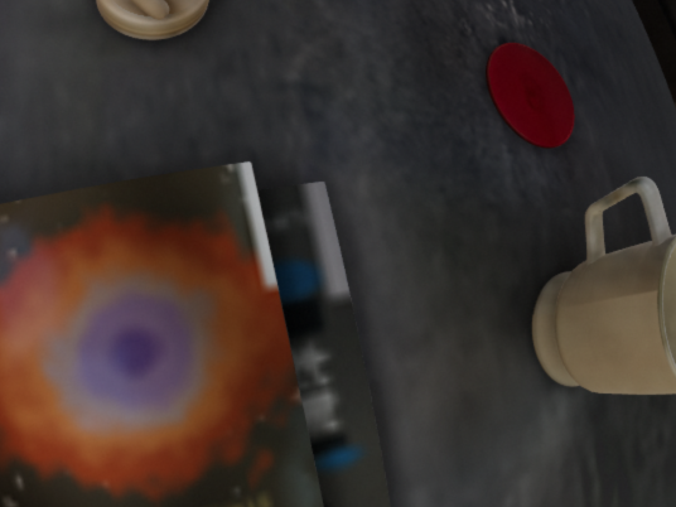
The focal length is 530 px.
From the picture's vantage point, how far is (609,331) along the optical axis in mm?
264

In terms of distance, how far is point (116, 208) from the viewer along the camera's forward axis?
8.49 inches

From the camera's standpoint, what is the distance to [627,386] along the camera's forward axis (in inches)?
10.60

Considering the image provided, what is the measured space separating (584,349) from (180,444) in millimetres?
223

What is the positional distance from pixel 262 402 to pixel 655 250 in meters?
0.216

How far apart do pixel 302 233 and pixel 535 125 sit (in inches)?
8.33

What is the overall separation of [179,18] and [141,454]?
231 millimetres

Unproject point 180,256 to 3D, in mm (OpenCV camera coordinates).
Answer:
(-67, 1, 222)

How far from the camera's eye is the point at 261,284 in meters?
0.233

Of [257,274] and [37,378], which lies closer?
[37,378]

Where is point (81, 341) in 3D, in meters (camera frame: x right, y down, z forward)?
(-0.105, 0.037, 0.200)

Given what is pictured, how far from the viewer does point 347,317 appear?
26.3 cm

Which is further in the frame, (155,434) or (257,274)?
(257,274)

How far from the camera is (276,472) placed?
0.719 ft

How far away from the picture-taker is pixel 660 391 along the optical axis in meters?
0.254

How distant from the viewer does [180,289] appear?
8.65 inches

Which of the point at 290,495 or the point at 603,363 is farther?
the point at 603,363

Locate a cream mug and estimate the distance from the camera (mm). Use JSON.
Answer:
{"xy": [602, 333], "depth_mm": 270}
